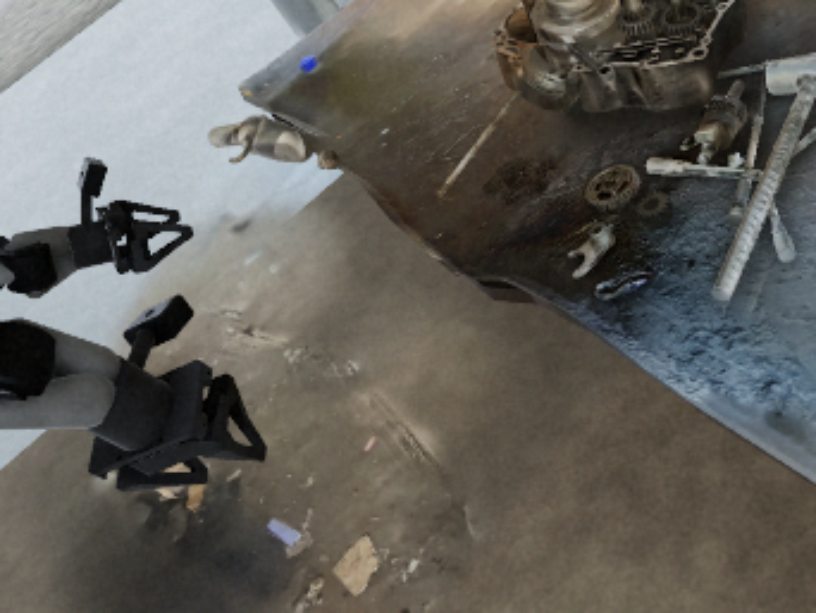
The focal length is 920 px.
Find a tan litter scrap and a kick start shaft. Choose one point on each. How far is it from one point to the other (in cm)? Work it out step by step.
Tan litter scrap: at (361, 573), depth ≈ 203.9 cm
Kick start shaft: at (716, 120), depth ≈ 96.3 cm
Difference in the image plane ≈ 99.9 cm
Depth difference = 203.9 − 96.3 = 107.6 cm
Straight-line distance = √(difference in the image plane² + depth difference²) = √(99.9² + 107.6²) = 146.8 cm
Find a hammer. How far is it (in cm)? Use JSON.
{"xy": [812, 72], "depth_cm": 95.7}
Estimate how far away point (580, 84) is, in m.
1.051
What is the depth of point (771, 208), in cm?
87.9
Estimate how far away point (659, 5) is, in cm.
117.6
